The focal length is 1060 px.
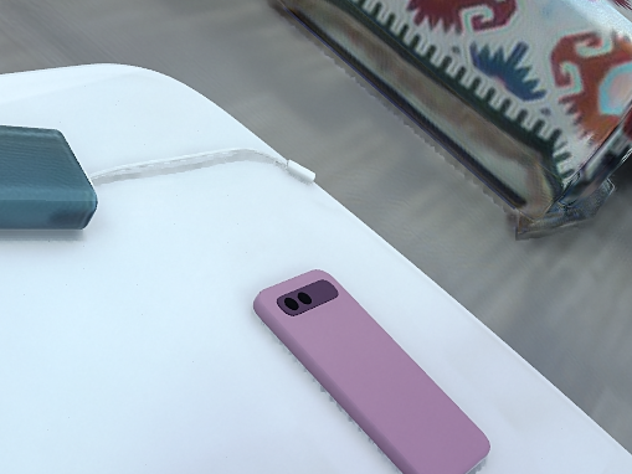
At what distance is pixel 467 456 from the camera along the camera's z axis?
0.621 metres

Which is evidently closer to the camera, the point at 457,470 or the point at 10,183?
the point at 10,183

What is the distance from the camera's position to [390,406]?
0.618 metres

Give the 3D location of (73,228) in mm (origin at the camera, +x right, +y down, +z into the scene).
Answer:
(-136, -5, 596)

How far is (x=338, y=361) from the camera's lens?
623 mm

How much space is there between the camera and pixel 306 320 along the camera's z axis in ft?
2.088

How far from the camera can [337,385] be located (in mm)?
608

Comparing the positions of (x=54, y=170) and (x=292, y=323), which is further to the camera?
(x=292, y=323)

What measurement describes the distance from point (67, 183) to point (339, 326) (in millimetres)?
186

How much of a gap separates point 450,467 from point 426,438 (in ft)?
0.069

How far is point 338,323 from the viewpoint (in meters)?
0.652

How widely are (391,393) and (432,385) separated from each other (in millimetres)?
39

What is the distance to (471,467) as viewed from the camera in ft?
2.022

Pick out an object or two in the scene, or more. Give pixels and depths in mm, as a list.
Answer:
- white cable (296, 169): 775 mm
- phone (359, 365): 631 mm

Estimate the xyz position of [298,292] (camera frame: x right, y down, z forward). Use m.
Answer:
(-0.011, 0.034, 0.653)

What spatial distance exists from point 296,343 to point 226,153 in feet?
0.586

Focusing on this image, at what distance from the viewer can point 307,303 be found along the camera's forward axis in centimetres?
64.8
